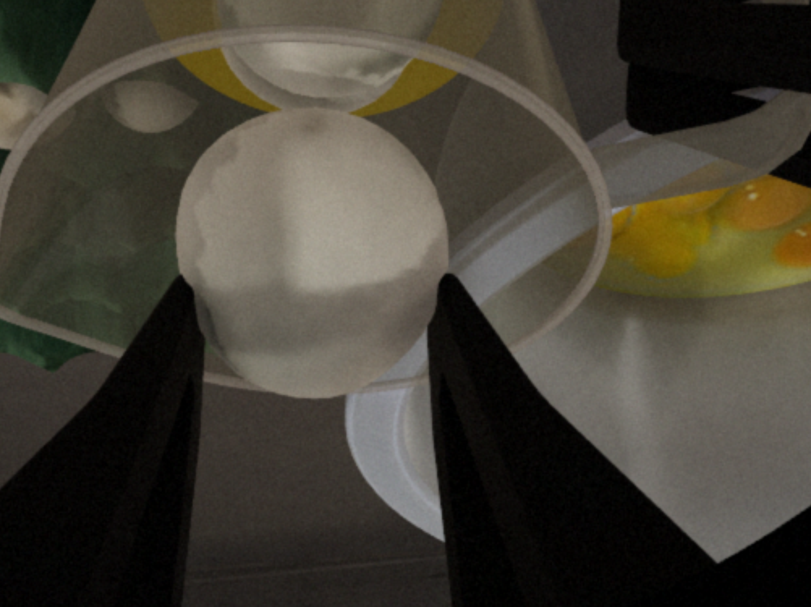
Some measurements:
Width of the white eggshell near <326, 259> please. 3.8cm
